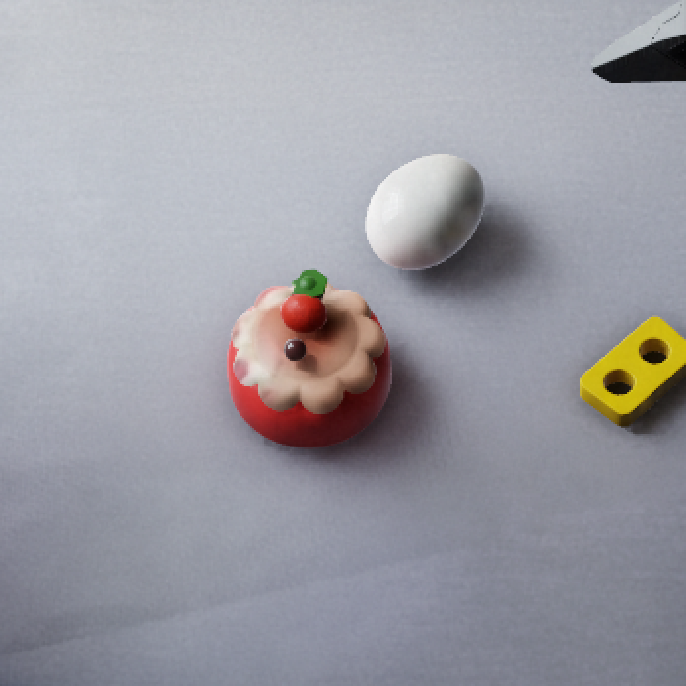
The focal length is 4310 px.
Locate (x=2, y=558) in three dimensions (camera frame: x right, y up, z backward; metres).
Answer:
(-0.132, -0.084, -1.670)

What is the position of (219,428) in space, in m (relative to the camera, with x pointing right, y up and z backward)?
(-0.049, -0.034, -1.698)

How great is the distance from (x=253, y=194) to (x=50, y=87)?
10.2 cm

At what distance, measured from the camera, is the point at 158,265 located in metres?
1.74

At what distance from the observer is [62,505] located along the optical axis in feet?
5.52

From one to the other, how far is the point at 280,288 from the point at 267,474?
73mm

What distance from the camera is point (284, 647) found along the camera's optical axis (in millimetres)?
1643

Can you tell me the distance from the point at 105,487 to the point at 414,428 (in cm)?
12.4

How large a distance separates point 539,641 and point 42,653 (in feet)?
0.62

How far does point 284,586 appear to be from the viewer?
1.66 m

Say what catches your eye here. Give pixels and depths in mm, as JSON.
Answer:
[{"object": "yellow rectangular block", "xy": [633, 367], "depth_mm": 1693}, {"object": "loose white egg", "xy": [409, 219], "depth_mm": 1703}]

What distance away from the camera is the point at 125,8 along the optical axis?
1813 mm

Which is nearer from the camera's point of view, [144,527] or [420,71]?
[144,527]

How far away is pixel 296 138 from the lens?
177.2cm

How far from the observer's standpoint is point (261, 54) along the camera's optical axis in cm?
179.7

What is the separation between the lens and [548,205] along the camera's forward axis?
1.75 metres
